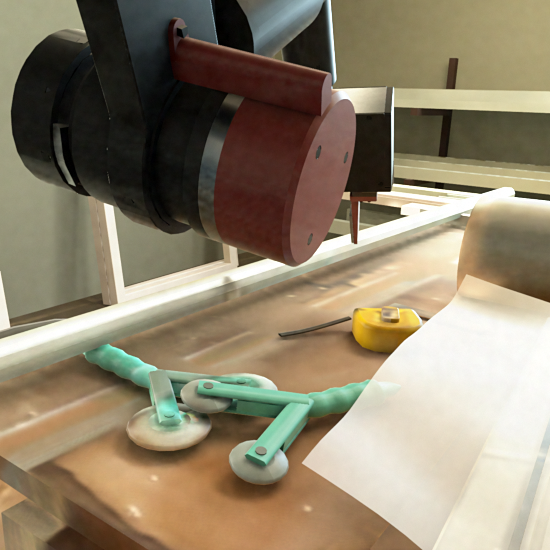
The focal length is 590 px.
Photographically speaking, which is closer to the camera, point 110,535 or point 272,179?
point 272,179

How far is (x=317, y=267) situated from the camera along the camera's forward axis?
712 millimetres

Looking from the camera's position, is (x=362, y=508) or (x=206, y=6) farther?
(x=362, y=508)

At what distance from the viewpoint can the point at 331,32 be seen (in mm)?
477

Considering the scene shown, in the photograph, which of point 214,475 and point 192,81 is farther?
point 214,475

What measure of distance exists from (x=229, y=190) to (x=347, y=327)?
408 millimetres

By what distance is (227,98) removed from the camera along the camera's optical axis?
19.0cm

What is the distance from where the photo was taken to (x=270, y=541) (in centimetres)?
29.5

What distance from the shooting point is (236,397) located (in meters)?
0.39

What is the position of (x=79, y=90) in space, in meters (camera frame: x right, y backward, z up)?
(-0.069, -0.209, 0.065)

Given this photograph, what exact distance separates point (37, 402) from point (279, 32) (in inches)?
11.65

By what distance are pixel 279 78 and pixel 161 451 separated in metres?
0.26

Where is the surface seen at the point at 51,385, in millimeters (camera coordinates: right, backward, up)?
(-167, -443, -82)

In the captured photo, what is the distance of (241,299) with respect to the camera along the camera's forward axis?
0.65 m

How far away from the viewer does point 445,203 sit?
4.062 ft

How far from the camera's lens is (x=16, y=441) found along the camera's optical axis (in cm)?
37.1

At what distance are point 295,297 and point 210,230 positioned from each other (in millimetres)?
463

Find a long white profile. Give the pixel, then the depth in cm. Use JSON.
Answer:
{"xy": [121, 321], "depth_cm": 48.7}
